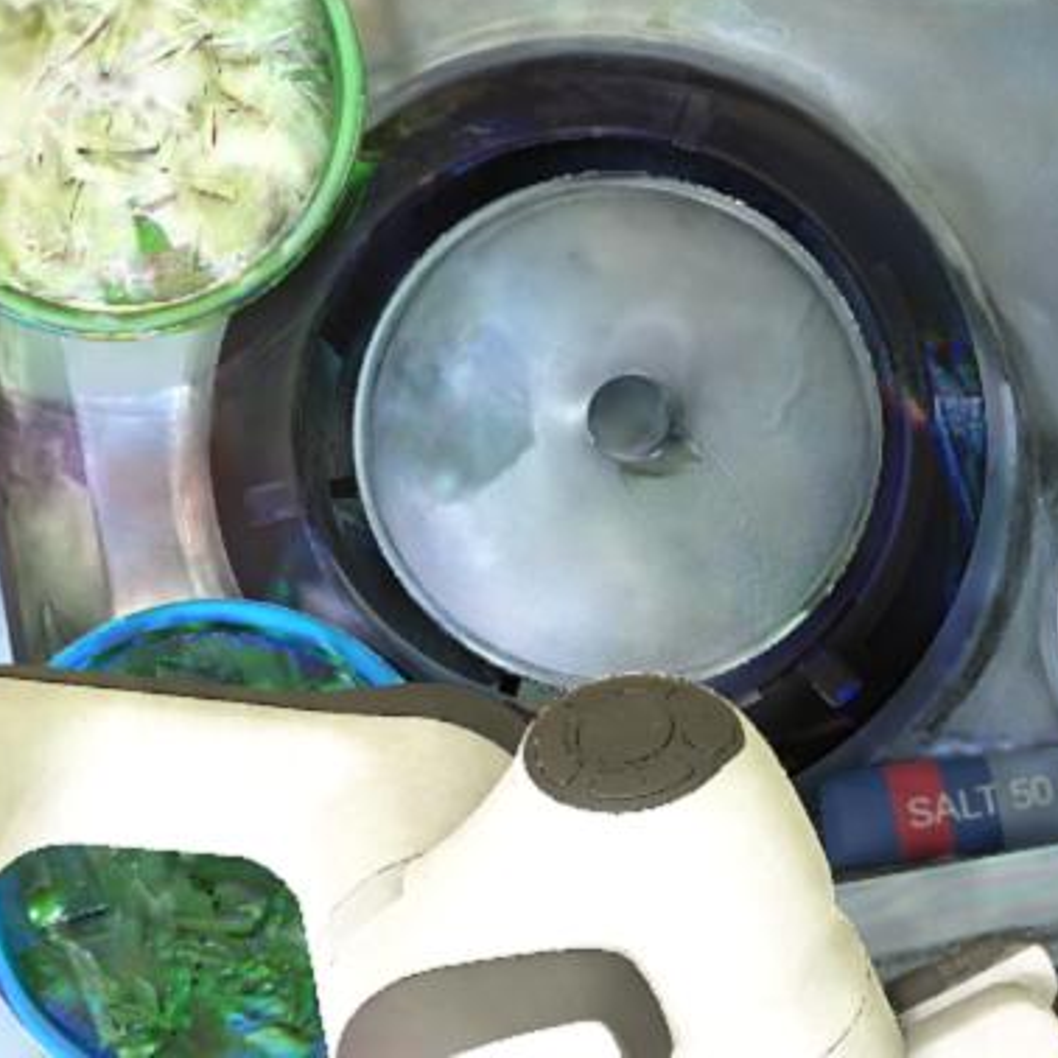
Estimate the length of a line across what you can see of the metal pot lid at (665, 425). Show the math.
Physical span: about 25.0 cm
Endpoints: (353, 445), (881, 412)
Apparent span = sqrt((881 - 353)^2 + (445 - 412)^2) = 529 px
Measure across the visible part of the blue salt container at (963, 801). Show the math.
Physical span: about 4.5 cm
Endpoints: (959, 759), (969, 850)
Apparent span = sqrt((969 - 959)^2 + (850 - 759)^2) = 92 px
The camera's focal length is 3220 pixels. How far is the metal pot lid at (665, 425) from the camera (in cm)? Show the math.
Depth = focal length * physical span / apparent span = 3220 * 25.0 / 529 = 152.2 cm
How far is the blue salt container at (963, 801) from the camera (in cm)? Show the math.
Depth = focal length * physical span / apparent span = 3220 * 4.5 / 92 = 157.5 cm
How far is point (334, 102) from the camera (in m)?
1.553
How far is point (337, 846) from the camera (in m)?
1.115
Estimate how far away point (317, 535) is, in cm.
158.0
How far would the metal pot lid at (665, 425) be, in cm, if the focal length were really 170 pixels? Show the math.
Depth = focal length * physical span / apparent span = 170 * 25.0 / 529 = 8.0 cm
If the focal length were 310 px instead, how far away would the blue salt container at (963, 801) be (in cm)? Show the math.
Depth = focal length * physical span / apparent span = 310 * 4.5 / 92 = 15.2 cm
